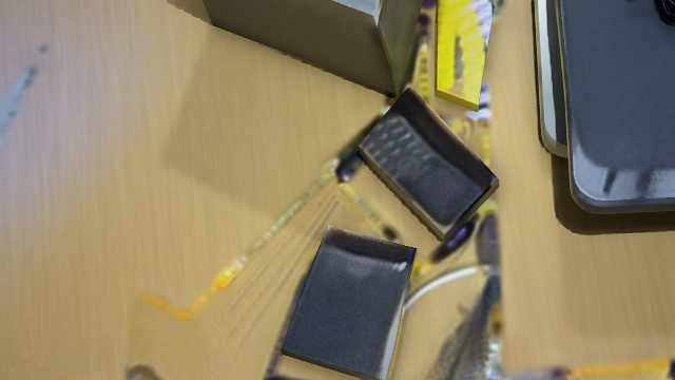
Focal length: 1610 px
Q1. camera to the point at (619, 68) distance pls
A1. ~106.9 centimetres

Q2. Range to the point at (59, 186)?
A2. ~112.7 centimetres

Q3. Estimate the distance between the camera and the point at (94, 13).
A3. ~118.7 centimetres

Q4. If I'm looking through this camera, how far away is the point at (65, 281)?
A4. ~109.5 centimetres

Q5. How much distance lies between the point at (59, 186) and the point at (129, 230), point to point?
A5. ~6.2 centimetres

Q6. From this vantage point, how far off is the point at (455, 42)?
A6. ~114.4 centimetres

